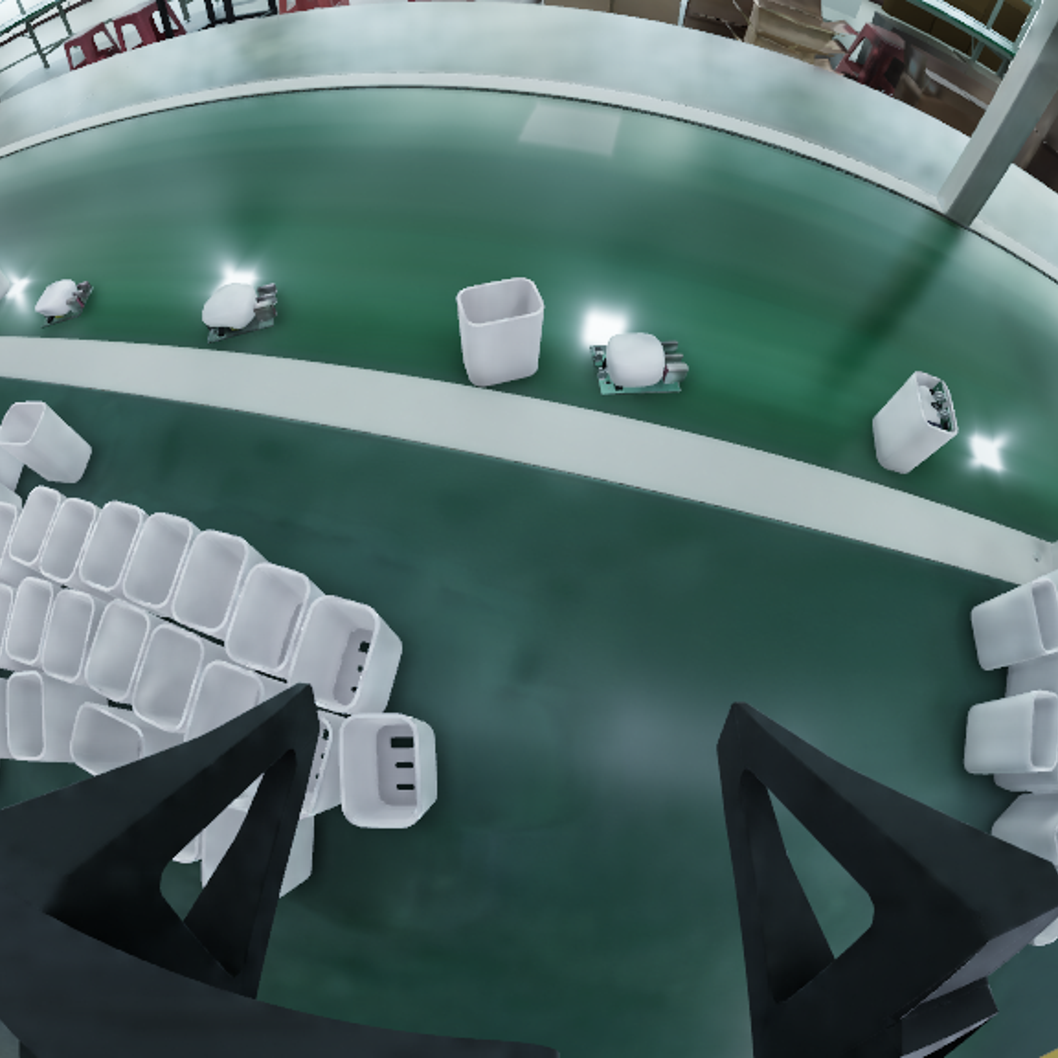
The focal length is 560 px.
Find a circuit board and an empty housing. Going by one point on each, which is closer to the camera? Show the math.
Circuit board: at (621, 370), depth: about 30.1 cm
Empty housing: at (151, 581), depth: about 22.6 cm
Depths: 22.6 < 30.1
Closer: empty housing
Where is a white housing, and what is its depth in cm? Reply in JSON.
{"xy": [915, 416], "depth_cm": 26.5}
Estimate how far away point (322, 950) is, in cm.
19.9
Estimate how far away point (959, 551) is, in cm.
28.0
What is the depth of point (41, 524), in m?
0.232
